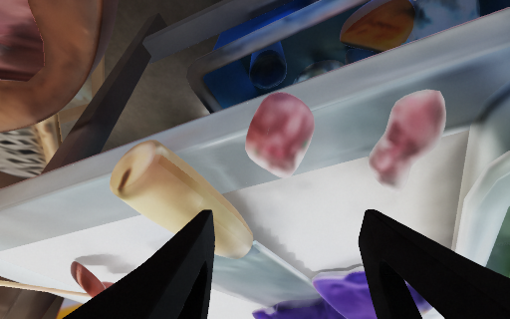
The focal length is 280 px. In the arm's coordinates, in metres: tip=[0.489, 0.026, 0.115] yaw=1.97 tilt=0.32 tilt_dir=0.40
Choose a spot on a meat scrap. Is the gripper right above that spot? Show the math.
Meat scrap: pixel (291, 124)
Going straight down, the gripper lands at: (279, 133)
Offset right in the picture ≈ 0.005 m
Offset up in the picture ≈ 0.003 m
Picture right, in the arm's axes = (cos(yaw), sin(yaw)) = (cos(1.97), sin(1.97)) = (-0.389, 0.921)
Picture up, in the arm's axes = (-sin(yaw), cos(yaw)) = (-0.921, -0.389)
Move = offset right × picture right + offset up × picture up = 0.005 × (-0.389, 0.921) + 0.003 × (-0.921, -0.389) = (-0.005, 0.003) m
New position = tip + move = (0.489, 0.026) + (-0.005, 0.003) = (0.484, 0.029) m
Distance to move = √((-0.005)² + 0.003²) = 0.006 m
Lined up (within 0.02 m)? 0.006 < 0.02, so yes
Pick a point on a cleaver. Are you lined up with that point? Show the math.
Cleaver: pixel (143, 173)
Going straight down, the gripper lands at: (279, 133)
Offset right in the picture ≈ -0.056 m
Offset up in the picture ≈ -0.010 m
Picture right, in the arm's axes = (cos(yaw), sin(yaw)) = (cos(1.97), sin(1.97)) = (-0.389, 0.921)
Picture up, in the arm's axes = (-sin(yaw), cos(yaw)) = (-0.921, -0.389)
Move = offset right × picture right + offset up × picture up = -0.056 × (-0.389, 0.921) + (-0.010) × (-0.921, -0.389) = (0.031, -0.048) m
New position = tip + move = (0.489, 0.026) + (0.031, -0.048) = (0.520, -0.022) m
Distance to move = √(0.031² + (-0.048)²) = 0.057 m
Lined up (within 0.02 m)? 0.057 ≥ 0.02, so no
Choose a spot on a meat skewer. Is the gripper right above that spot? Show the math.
Meat skewer: pixel (88, 278)
Going straight down, the gripper lands at: (279, 133)
Offset right in the picture ≈ -0.145 m
Offset up in the picture ≈ -0.151 m
Picture right, in the arm's axes = (cos(yaw), sin(yaw)) = (cos(1.97), sin(1.97)) = (-0.389, 0.921)
Picture up, in the arm's axes = (-sin(yaw), cos(yaw)) = (-0.921, -0.389)
Move = offset right × picture right + offset up × picture up = -0.145 × (-0.389, 0.921) + (-0.151) × (-0.921, -0.389) = (0.195, -0.075) m
New position = tip + move = (0.489, 0.026) + (0.195, -0.075) = (0.684, -0.049) m
Distance to move = √(0.195² + (-0.075)²) = 0.209 m
Lined up (within 0.02 m)? 0.209 ≥ 0.02, so no
